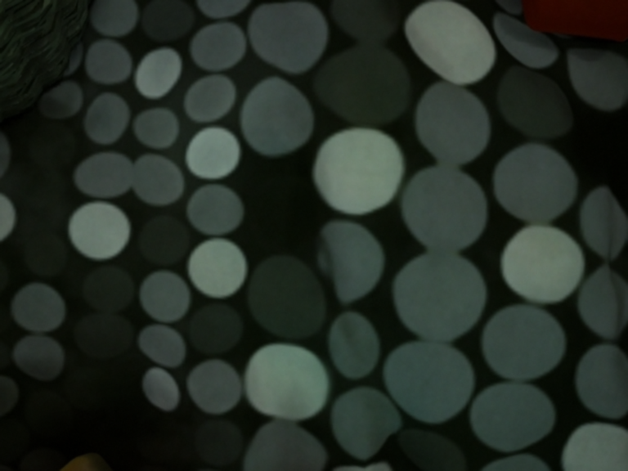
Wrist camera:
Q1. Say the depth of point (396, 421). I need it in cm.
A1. 37.5 centimetres

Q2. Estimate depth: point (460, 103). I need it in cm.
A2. 37.1 centimetres

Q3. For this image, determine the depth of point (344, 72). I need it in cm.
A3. 36.3 centimetres

